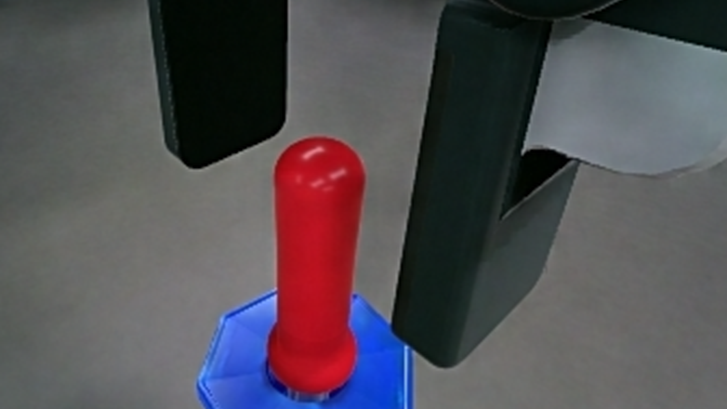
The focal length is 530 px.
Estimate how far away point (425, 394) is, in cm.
20.0
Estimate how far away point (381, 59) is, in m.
0.475
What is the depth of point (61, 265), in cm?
25.7
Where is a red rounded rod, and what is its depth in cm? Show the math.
Location: (303, 332)
Endpoints: (277, 268), (354, 271)
Span in pixels = sqrt((354 - 277)^2 + (271 - 268)^2) = 77 px
Actual span ≈ 1.1 cm
Distance = focal length * actual span / span in pixels = 530 * 1.1 / 77 = 7.6 cm
